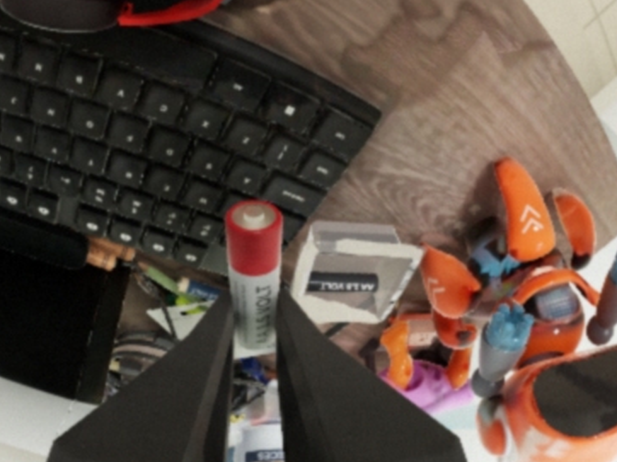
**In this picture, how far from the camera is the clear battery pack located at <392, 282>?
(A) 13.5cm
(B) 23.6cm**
(B) 23.6cm

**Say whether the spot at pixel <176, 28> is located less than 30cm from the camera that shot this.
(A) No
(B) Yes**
(B) Yes

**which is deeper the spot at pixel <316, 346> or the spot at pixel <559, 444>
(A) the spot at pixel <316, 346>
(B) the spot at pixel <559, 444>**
(B) the spot at pixel <559, 444>

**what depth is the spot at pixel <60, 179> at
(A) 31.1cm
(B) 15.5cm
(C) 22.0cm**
(B) 15.5cm

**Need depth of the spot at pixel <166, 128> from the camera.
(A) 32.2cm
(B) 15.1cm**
(B) 15.1cm

